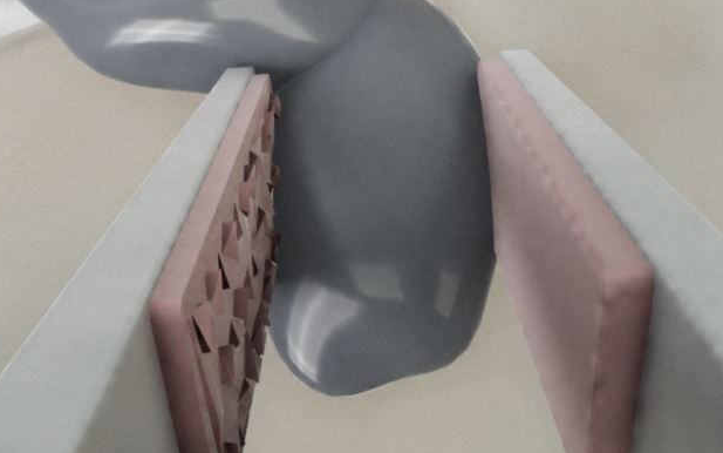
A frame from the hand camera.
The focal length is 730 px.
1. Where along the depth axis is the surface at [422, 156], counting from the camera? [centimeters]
That's 8.6 centimeters.
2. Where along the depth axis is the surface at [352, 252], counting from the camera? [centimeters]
That's 8.2 centimeters.
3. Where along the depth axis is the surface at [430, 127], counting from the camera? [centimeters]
That's 8.8 centimeters.
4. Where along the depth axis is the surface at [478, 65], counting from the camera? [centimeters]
That's 9.1 centimeters.
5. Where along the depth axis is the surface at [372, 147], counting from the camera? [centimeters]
That's 8.7 centimeters.
